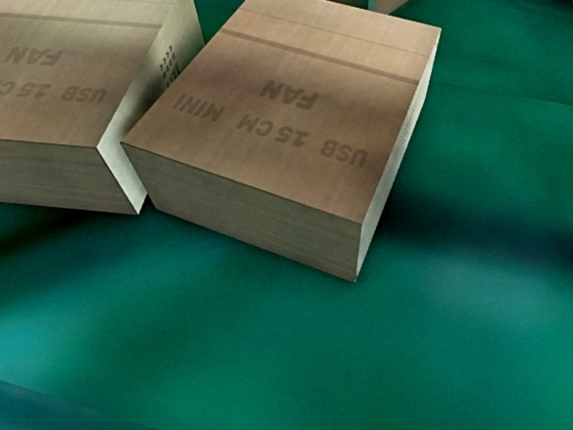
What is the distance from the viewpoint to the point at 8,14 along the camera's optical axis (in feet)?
1.489

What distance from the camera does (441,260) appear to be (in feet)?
1.286

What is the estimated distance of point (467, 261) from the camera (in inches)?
15.33

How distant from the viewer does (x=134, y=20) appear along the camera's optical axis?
43.8 cm

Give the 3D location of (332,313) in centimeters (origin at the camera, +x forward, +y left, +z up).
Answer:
(37.8, -3.9, -7.6)

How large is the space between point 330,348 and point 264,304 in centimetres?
6.3

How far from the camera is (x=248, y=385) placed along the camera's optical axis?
357 millimetres

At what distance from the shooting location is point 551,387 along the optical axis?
0.335 m

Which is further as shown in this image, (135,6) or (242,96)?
(135,6)

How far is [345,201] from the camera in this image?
317 millimetres

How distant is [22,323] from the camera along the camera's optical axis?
0.398 meters

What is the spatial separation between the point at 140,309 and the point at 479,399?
0.267 meters

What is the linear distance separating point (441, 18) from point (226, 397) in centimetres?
50.3

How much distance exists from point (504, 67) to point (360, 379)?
0.391 m

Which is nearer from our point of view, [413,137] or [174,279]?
[174,279]

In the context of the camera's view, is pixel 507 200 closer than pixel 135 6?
Yes

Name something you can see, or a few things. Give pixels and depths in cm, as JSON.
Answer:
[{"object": "closed brown box", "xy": [77, 35], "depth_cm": 43.1}]

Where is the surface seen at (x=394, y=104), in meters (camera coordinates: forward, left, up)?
(0.361, -0.089, 0.090)
